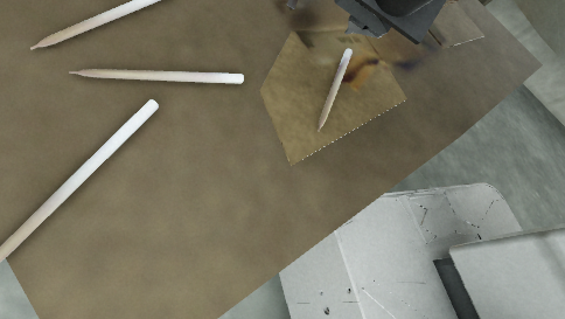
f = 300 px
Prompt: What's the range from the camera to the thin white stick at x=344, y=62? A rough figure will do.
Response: The thin white stick at x=344, y=62 sits about 50 cm away.

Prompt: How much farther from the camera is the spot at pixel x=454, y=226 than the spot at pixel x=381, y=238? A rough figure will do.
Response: 12 cm, approximately.

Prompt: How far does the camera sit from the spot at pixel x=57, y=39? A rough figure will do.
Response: About 26 cm.

